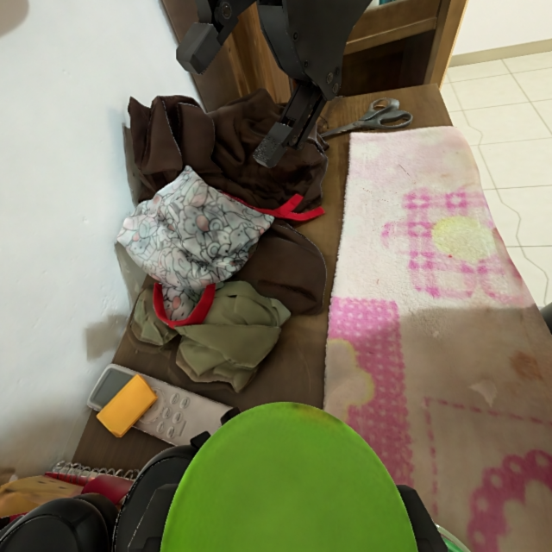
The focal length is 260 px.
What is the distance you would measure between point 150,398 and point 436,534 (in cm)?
25.3

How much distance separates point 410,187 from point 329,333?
0.768ft

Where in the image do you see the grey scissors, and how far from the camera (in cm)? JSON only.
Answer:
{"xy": [383, 116], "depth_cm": 44.0}

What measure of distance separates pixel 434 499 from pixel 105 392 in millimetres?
312

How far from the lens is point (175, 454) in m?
0.159

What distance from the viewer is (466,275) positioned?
0.280 meters

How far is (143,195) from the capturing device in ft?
1.204

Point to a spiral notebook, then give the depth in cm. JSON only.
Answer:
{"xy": [65, 473], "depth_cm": 24.4}

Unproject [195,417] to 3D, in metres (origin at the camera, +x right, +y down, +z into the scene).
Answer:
(-0.076, 0.133, 0.250)

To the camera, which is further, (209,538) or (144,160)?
(144,160)

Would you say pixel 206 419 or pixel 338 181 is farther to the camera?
pixel 338 181

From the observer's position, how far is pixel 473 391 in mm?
227

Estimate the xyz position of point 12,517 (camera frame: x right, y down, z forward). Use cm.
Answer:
(-18.6, 17.0, 18.7)

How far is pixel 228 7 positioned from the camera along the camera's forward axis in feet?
0.391

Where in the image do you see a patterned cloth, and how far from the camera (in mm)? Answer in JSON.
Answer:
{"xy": [192, 259], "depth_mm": 292}

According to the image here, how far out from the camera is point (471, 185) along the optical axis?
0.339m

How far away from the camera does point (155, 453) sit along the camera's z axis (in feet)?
0.833

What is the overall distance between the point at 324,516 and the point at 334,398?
0.185m

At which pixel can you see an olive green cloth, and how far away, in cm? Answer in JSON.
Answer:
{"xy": [235, 317], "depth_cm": 27.7}

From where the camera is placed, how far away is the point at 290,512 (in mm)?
72
